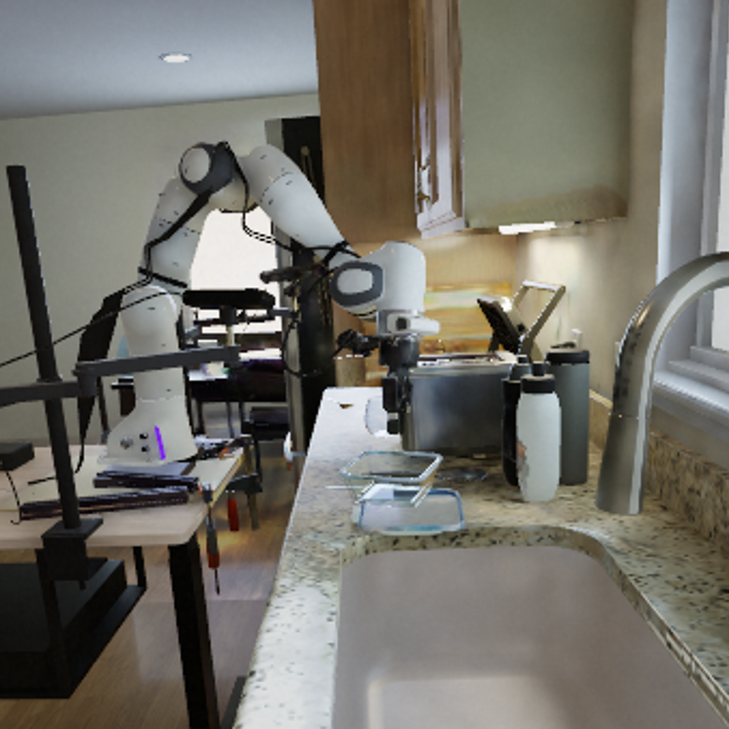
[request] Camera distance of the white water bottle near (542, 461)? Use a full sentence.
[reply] Seen from the camera, the white water bottle near (542, 461) lies at a depth of 116.1 cm.
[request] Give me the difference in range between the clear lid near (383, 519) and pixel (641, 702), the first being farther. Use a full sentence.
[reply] Relative to the camera, the clear lid near (383, 519) is deeper than pixel (641, 702) by 27.6 cm.
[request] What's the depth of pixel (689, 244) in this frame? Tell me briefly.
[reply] The distance between the lens and pixel (689, 244) is 119.7 cm.
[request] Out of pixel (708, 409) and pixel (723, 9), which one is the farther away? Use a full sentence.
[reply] Looking at pixel (708, 409) and pixel (723, 9), the one further back is pixel (723, 9).
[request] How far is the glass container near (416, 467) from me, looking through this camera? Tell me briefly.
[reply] The glass container near (416, 467) sits 125.9 cm from the camera.
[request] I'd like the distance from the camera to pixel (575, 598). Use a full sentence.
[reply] The estimated depth of pixel (575, 598) from the camera is 107.3 cm.
